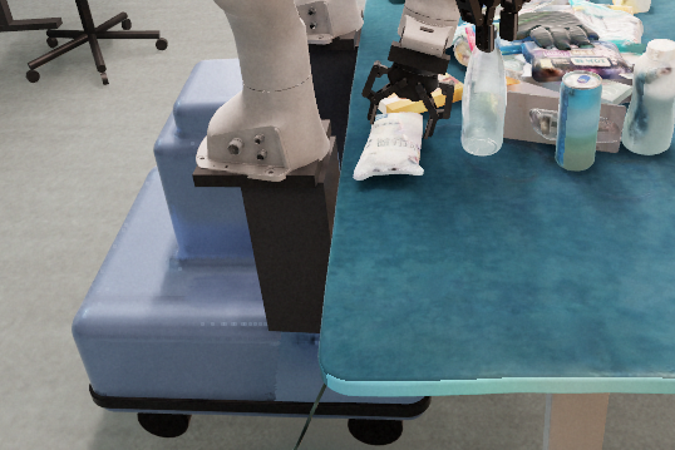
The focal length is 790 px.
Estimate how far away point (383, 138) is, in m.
1.27
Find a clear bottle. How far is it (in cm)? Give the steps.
Location: (492, 97)
Opposite edges: (461, 97), (506, 97)
Size in the image = 506 - 461 = 45 px
Real size ≈ 6.8 cm
Distance from the camera = focal length * real size / size in the image = 790 * 6.8 / 45 = 119.4 cm
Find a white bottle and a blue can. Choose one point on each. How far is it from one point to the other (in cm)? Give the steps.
White bottle: at (656, 97), depth ≈ 116.3 cm
Blue can: at (579, 153), depth ≈ 118.5 cm
Difference across the image ≈ 13.5 cm
Depth difference = 118.5 - 116.3 = 2.2 cm
Total distance = sqrt(difference across the image^2 + depth difference^2) = sqrt(13.5^2 + 2.2^2) = 13.7 cm
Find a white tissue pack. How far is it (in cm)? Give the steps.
Location: (390, 157)
Opposite edges: (365, 146), (420, 146)
Size in the image = 420 - 365 = 55 px
Real size ≈ 8.7 cm
Distance from the camera = focal length * real size / size in the image = 790 * 8.7 / 55 = 125.0 cm
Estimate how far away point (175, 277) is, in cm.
165.4
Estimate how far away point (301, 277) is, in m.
1.39
